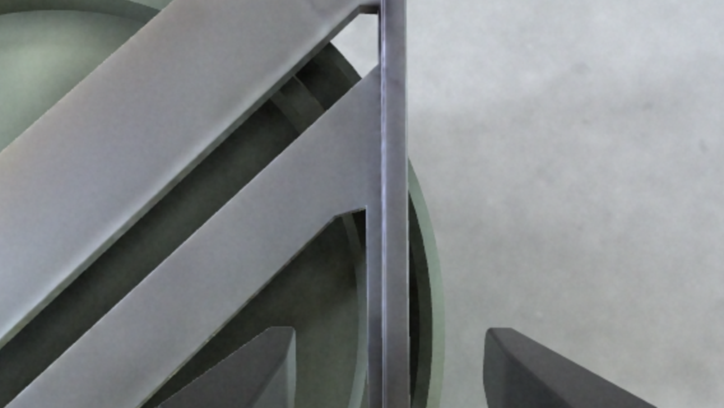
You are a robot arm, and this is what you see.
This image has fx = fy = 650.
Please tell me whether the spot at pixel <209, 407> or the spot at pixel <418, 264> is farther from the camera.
the spot at pixel <418, 264>
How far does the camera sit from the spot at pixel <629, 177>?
about 36.7 centimeters
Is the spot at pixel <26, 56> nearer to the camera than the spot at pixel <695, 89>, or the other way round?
the spot at pixel <26, 56>
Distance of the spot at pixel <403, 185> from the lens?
about 10.9 centimeters
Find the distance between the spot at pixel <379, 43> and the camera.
about 11.9 centimeters
